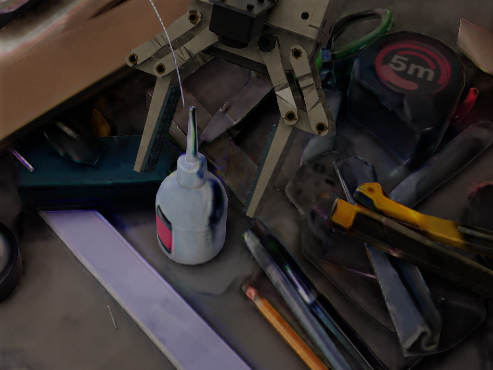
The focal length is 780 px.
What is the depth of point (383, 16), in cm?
60.8
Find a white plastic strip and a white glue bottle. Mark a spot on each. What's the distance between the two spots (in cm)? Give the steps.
White plastic strip: pixel (108, 251), depth ≈ 48.1 cm
White glue bottle: pixel (205, 202), depth ≈ 44.6 cm
Gap across the image ≈ 6.9 cm
Depth gap = 48.1 - 44.6 = 3.5 cm
Straight-line distance = sqrt(gap across the image^2 + depth gap^2) = sqrt(6.9^2 + 3.5^2) = 7.7 cm
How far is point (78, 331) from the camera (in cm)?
45.0
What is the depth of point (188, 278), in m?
0.477
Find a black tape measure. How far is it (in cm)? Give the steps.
Pixel: (396, 98)
Opposite edges: (371, 133), (446, 44)
Span in the image = sqrt((446 - 371)^2 + (133 - 44)^2) = 116 px
Real span ≈ 8.6 cm
Depth = focal length * real span / span in the image = 780 * 8.6 / 116 = 57.8 cm
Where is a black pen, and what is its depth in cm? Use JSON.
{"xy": [281, 262], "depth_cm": 47.1}
